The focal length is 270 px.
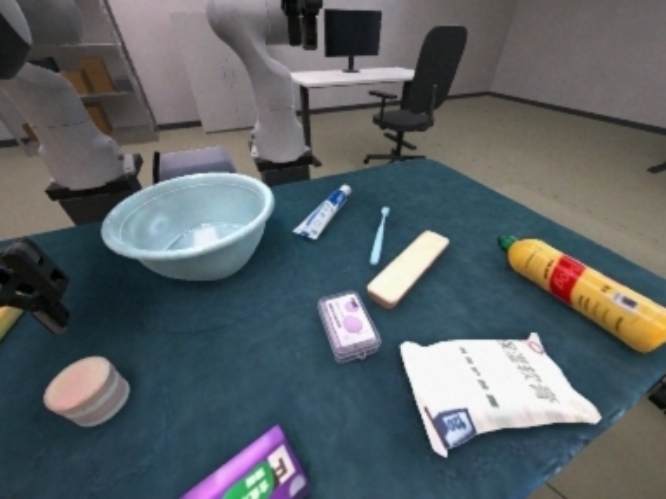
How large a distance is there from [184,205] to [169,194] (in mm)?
34

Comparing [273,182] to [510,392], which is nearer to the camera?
[510,392]

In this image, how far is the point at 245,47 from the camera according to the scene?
24.95 inches

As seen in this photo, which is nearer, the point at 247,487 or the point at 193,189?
the point at 247,487

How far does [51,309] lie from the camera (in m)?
0.268

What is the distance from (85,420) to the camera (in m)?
0.284

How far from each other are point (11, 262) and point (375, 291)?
0.379 m

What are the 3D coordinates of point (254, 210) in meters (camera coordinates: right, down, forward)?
(-0.163, -0.082, 0.559)

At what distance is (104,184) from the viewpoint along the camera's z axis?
27.19 inches

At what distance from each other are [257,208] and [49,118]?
0.499 meters

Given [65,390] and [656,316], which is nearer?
[65,390]

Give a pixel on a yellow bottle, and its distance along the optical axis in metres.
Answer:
(587, 288), 0.372 metres

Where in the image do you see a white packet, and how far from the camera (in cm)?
(489, 380), 29.7 cm

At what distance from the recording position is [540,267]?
41.7 centimetres

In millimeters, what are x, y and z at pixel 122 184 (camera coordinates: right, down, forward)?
(-544, -170, 704)

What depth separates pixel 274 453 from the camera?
243 millimetres

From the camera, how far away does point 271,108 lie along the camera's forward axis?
2.374ft

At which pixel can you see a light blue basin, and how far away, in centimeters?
[165,224], 53.4 centimeters

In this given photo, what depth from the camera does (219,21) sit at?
592mm

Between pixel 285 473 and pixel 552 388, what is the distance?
0.979ft
